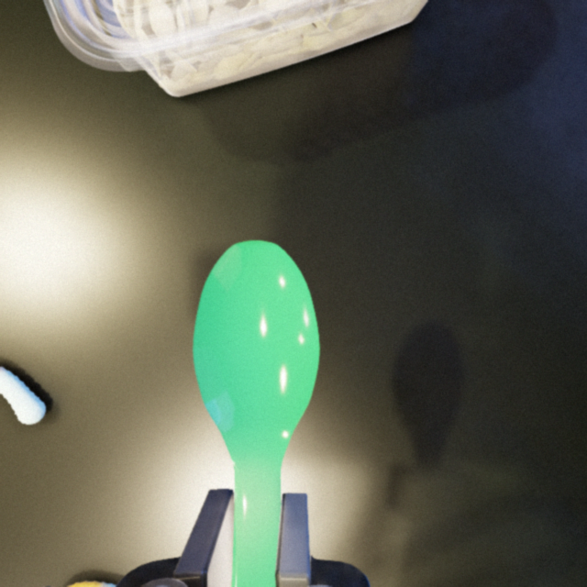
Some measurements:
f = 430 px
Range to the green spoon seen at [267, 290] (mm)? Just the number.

121

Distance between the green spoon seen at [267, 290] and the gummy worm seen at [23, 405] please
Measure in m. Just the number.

0.157

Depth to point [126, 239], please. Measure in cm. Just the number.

22.2

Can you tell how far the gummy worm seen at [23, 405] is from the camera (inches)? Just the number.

8.1

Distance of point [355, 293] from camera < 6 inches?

No.

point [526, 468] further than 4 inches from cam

Yes.

